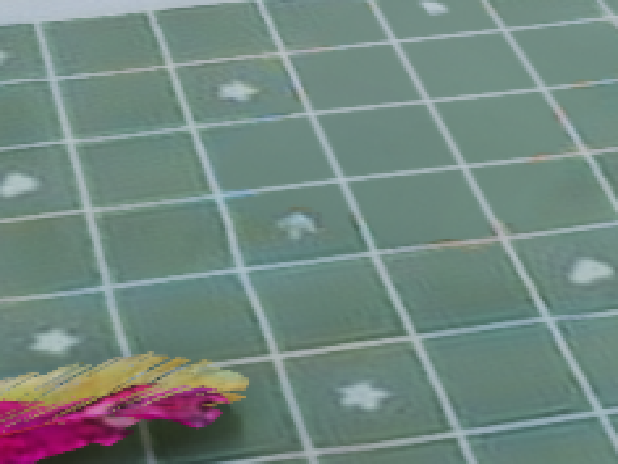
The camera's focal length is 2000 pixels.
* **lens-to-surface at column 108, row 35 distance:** 84.6 cm.
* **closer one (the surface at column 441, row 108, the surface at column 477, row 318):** The surface at column 477, row 318.
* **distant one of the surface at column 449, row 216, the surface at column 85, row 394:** The surface at column 449, row 216.
